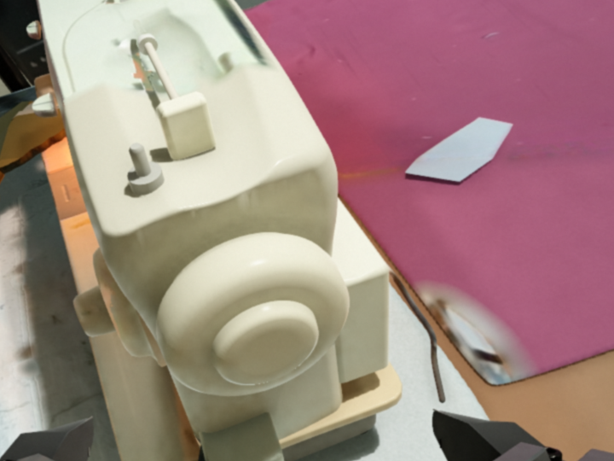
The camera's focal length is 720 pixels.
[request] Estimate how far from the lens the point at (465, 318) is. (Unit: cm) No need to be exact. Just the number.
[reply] 56
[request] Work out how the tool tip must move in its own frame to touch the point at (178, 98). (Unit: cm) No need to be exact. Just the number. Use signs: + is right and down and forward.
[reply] [-3, -11, +7]
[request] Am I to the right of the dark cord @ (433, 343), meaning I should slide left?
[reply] No.
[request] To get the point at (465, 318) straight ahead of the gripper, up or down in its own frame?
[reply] down
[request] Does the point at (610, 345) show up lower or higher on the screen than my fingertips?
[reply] Higher.
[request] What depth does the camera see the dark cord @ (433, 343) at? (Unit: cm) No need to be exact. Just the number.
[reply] 52
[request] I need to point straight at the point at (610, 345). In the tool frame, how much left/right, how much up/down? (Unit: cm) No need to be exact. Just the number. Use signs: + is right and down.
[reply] [+27, +5]
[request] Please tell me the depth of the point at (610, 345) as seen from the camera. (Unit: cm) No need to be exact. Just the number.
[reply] 53
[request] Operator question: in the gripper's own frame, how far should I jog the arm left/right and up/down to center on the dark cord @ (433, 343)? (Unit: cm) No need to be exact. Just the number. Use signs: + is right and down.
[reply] [+14, +4]
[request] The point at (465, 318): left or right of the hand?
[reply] right
